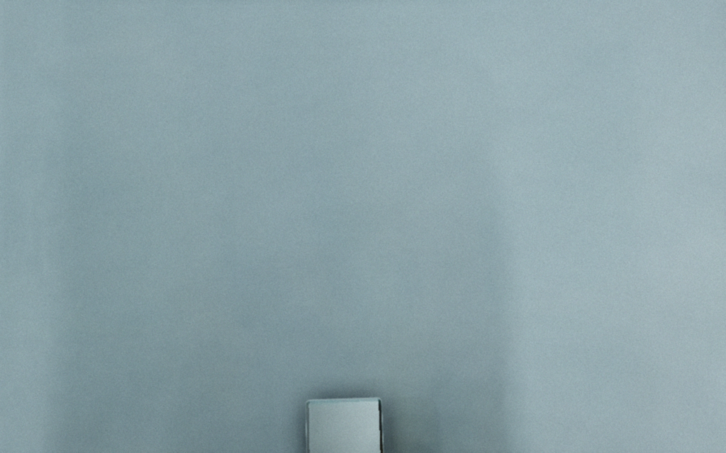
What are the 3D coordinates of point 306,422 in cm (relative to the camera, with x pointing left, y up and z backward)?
(0.6, -2.2, -8.8)

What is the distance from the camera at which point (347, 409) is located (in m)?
0.088

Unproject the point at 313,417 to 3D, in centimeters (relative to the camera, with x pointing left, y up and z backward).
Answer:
(0.6, -2.2, -8.8)

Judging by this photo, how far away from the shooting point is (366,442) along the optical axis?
0.087m

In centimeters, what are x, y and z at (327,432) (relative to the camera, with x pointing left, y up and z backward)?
(0.4, -2.3, -8.7)

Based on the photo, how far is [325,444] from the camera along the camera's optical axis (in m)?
0.087

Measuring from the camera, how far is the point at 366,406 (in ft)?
0.288

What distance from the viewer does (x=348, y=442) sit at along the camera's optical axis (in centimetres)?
8.7

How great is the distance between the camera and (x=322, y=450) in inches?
3.42

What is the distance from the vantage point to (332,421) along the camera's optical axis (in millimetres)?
88

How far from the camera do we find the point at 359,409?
0.088 meters

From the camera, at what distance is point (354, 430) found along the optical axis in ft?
0.286
